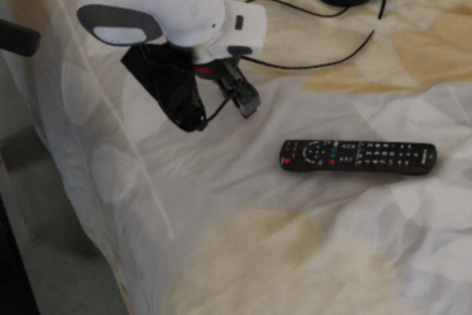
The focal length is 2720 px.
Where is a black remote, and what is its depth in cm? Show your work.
Location: (337, 160)
Edges: (279, 155), (436, 159)
Size in the image = √((436 - 279)² + (159 - 155)²) = 157 px
Actual size ≈ 21.0 cm
Depth = focal length · actual size / size in the image = 2720 · 21.0 / 157 = 363.8 cm
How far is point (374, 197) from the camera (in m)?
3.551
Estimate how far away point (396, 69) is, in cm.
371.3
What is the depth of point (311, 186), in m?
3.610
